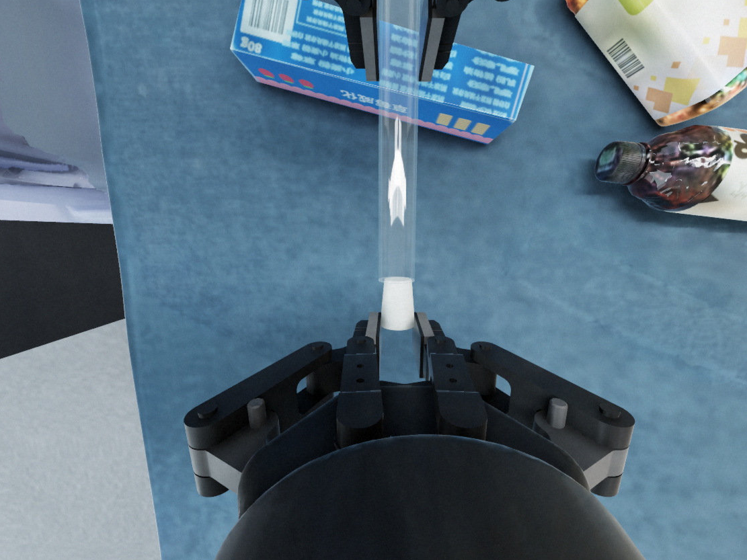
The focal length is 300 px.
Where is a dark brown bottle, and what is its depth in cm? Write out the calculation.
Position in the image: (688, 165)
Opposite edges: (717, 217), (727, 127)
Size in the image = √((727 - 717)² + (217 - 127)²) = 91 px
Physical size ≈ 6.8 cm
Distance from the camera = focal length · physical size / size in the image = 300 · 6.8 / 91 = 22.4 cm
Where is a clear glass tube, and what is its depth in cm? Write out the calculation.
Position in the image: (399, 151)
Opposite edges: (379, 121), (417, 122)
Size in the image = √((417 - 379)² + (122 - 121)²) = 38 px
Physical size ≈ 1.9 cm
Distance from the camera = focal length · physical size / size in the image = 300 · 1.9 / 38 = 15.0 cm
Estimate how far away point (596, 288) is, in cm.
29.2
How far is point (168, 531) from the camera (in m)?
0.334
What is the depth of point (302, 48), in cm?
21.2
